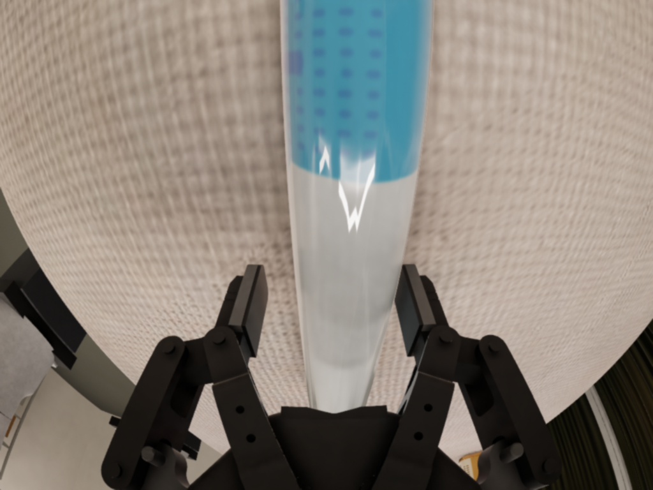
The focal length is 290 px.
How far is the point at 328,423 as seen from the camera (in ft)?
0.23

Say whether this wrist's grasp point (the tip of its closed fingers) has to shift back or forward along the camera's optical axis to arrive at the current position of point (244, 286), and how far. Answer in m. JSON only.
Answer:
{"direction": "back", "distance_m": 0.019}

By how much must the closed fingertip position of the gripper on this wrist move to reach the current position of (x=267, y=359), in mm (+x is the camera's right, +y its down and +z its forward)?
(-49, 74, 80)

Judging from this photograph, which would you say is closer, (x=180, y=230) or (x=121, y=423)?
(x=121, y=423)

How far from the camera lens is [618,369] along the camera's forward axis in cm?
45.0

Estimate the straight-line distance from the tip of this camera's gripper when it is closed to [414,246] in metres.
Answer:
0.05

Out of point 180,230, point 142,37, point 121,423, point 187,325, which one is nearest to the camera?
point 121,423

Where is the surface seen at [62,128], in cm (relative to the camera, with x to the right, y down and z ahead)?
(-15.0, -6.6, 10.5)

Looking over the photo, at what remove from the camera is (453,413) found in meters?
0.29

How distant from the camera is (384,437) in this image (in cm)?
6.6

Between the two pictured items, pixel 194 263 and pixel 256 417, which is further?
pixel 194 263

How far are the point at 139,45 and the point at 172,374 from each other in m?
0.13

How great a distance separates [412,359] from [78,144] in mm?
271

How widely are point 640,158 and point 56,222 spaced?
399 mm

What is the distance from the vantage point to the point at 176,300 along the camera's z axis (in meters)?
0.18

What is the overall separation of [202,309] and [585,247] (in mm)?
266

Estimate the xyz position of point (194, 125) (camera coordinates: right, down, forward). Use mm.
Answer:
(-58, -53, 110)

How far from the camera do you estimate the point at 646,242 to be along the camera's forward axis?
0.13m

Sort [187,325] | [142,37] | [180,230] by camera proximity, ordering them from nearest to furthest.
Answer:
1. [142,37]
2. [180,230]
3. [187,325]

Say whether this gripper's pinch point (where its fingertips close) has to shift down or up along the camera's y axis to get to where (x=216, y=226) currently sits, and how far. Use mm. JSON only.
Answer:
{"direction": "up", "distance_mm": 27}

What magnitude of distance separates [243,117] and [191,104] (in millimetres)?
25

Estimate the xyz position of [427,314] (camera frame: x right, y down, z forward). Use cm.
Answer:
(3.8, 2.6, 10.2)

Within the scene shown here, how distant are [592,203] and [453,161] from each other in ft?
0.35

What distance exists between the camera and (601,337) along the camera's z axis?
0.21m

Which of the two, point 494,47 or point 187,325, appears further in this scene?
point 187,325

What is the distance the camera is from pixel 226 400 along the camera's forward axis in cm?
6.9

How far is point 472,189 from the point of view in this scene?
4.88 inches
